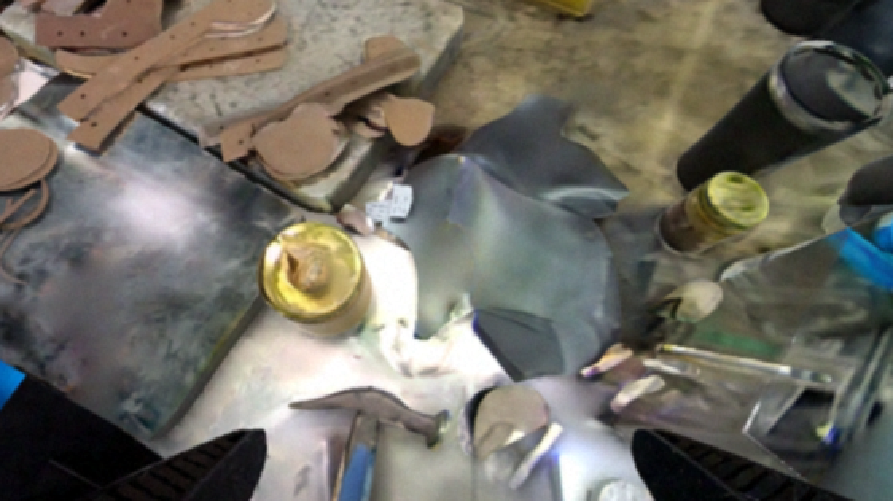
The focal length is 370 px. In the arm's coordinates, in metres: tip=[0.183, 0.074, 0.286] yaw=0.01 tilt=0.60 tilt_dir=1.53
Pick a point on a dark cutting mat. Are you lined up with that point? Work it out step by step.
Dark cutting mat: pixel (150, 275)
Spot straight below the gripper: (418, 398)
Error right in the picture ≈ -0.249 m
Error up in the picture ≈ 0.107 m
Picture right, in the arm's axes = (cos(yaw), sin(yaw)) = (cos(0.01), sin(0.01)) = (1.000, 0.010)
Picture up, in the arm's axes = (-sin(yaw), cos(yaw)) = (-0.010, 1.000)
Move = error right × picture right + error up × picture up = -0.249 × (1.000, 0.010) + 0.107 × (-0.010, 1.000) = (-0.250, 0.105) m
Goal = tip + move = (0.183, 0.074) + (-0.250, 0.105) = (-0.067, 0.179) m
Length of the move = √((-0.250)² + 0.105²) = 0.271 m
Lined up (within 0.02 m)? 0.271 ≥ 0.02, so no
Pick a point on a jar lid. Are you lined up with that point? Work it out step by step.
Jar lid: pixel (303, 260)
Spot straight below the gripper: (418, 398)
Error right in the picture ≈ -0.092 m
Error up in the picture ≈ 0.102 m
Picture right, in the arm's axes = (cos(yaw), sin(yaw)) = (cos(0.01), sin(0.01)) = (1.000, 0.010)
Picture up, in the arm's axes = (-sin(yaw), cos(yaw)) = (-0.010, 1.000)
Move = error right × picture right + error up × picture up = -0.092 × (1.000, 0.010) + 0.102 × (-0.010, 1.000) = (-0.093, 0.101) m
Goal = tip + move = (0.183, 0.074) + (-0.093, 0.101) = (0.090, 0.175) m
Length of the move = √((-0.093)² + 0.101²) = 0.137 m
Lined up (within 0.02 m)? 0.137 ≥ 0.02, so no
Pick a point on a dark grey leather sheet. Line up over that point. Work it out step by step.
Dark grey leather sheet: pixel (532, 190)
Spot straight below the gripper: (418, 398)
Error right in the picture ≈ 0.120 m
Error up in the picture ≈ 0.210 m
Picture right, in the arm's axes = (cos(yaw), sin(yaw)) = (cos(0.01), sin(0.01)) = (1.000, 0.010)
Picture up, in the arm's axes = (-sin(yaw), cos(yaw)) = (-0.010, 1.000)
Move = error right × picture right + error up × picture up = 0.120 × (1.000, 0.010) + 0.210 × (-0.010, 1.000) = (0.118, 0.211) m
Goal = tip + move = (0.183, 0.074) + (0.118, 0.211) = (0.301, 0.285) m
Length of the move = √(0.118² + 0.211²) = 0.242 m
Lined up already (within 0.02 m)? 0.242 ≥ 0.02, so no
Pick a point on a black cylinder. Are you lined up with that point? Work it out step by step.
Black cylinder: pixel (828, 78)
Spot straight below the gripper: (418, 398)
Error right in the picture ≈ 0.344 m
Error up in the picture ≈ 0.259 m
Picture right, in the arm's axes = (cos(yaw), sin(yaw)) = (cos(0.01), sin(0.01)) = (1.000, 0.010)
Picture up, in the arm's axes = (-sin(yaw), cos(yaw)) = (-0.010, 1.000)
Move = error right × picture right + error up × picture up = 0.344 × (1.000, 0.010) + 0.259 × (-0.010, 1.000) = (0.341, 0.262) m
Goal = tip + move = (0.183, 0.074) + (0.341, 0.262) = (0.524, 0.336) m
Length of the move = √(0.341² + 0.262²) = 0.430 m
Lined up (within 0.02 m)? 0.430 ≥ 0.02, so no
